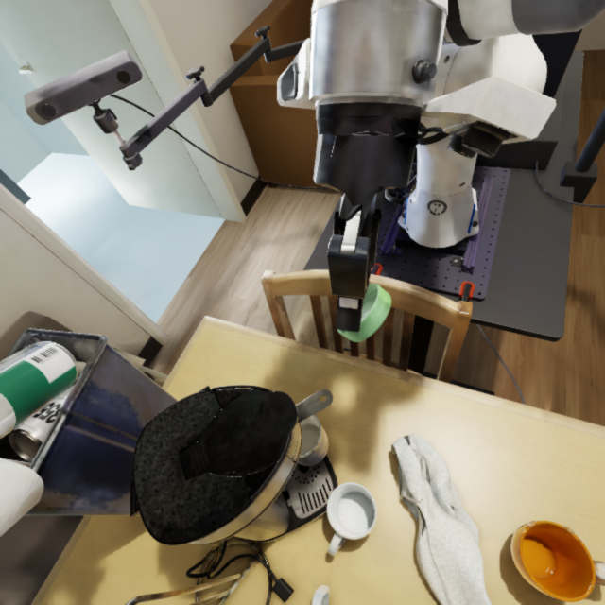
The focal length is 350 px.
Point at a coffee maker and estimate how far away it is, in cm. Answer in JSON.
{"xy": [246, 473], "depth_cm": 39.3}
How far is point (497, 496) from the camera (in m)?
0.582
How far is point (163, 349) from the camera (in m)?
1.853
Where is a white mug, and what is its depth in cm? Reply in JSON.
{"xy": [354, 511], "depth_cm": 60.7}
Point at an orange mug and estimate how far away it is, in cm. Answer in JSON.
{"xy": [567, 559], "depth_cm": 49.6}
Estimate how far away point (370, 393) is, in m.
0.720
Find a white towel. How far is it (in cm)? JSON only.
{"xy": [444, 532], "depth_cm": 52.3}
